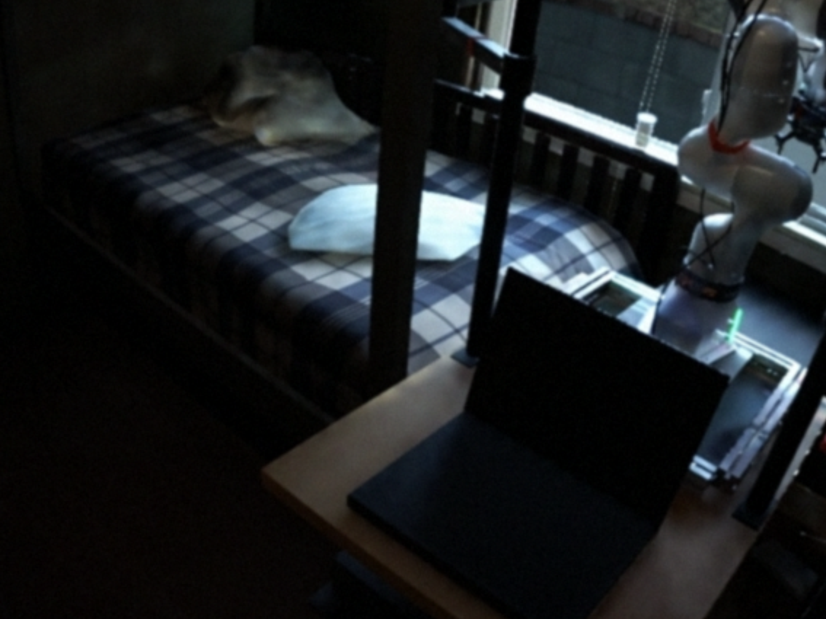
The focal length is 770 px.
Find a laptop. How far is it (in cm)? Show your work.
Position in the image: (573, 517)
Edges: (455, 582), (634, 326)
Size in the image = √((634 - 455)² + (582 - 326)²) = 312 px
Real size ≈ 41.6 cm
Depth = focal length · real size / size in the image = 770 · 41.6 / 312 = 102.7 cm
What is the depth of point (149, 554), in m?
1.852
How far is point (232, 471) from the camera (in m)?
2.132
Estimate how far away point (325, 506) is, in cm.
104.2
